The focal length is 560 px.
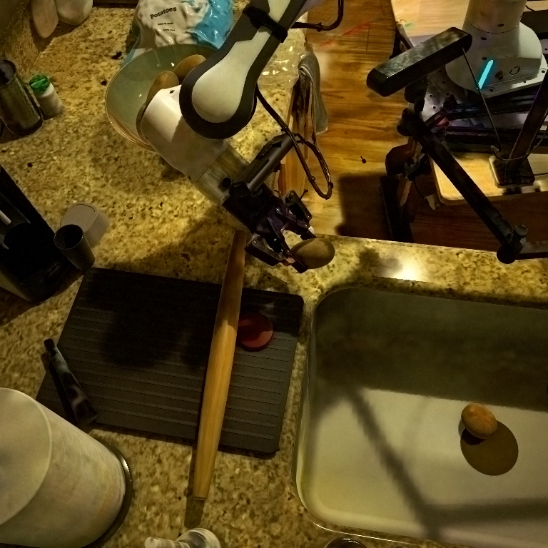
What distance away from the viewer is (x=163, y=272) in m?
1.068

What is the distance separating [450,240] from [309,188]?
1.934 feet

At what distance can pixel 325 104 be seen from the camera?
2.489m

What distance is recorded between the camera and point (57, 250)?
107.8 cm

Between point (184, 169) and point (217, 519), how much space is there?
1.770 ft

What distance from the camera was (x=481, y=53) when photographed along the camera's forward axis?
119.8 centimetres

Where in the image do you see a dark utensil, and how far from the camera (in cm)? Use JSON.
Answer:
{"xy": [85, 414], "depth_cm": 89.8}

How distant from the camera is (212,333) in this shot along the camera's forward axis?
3.144ft

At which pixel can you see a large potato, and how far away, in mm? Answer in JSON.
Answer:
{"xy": [308, 249], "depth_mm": 903}

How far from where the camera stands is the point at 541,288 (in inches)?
39.61

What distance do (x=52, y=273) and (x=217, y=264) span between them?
12.25 inches

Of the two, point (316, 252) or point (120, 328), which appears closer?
point (316, 252)

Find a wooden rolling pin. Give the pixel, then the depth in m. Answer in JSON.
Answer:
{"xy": [221, 360], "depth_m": 0.919}

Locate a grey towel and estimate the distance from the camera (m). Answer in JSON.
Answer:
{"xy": [318, 115], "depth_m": 1.611}

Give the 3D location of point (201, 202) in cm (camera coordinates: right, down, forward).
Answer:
(-14.7, -14.6, 114.2)

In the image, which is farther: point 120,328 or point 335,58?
point 335,58

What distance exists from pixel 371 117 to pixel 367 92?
151 mm

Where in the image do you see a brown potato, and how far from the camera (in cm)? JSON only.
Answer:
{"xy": [474, 422], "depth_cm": 108.2}

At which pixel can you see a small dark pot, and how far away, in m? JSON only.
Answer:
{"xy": [75, 251], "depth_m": 1.012}

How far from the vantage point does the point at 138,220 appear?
1.129 metres

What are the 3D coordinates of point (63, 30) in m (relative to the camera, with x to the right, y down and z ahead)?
(-0.534, -0.620, 1.426)

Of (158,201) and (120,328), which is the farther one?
(158,201)

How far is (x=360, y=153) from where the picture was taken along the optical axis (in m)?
2.344
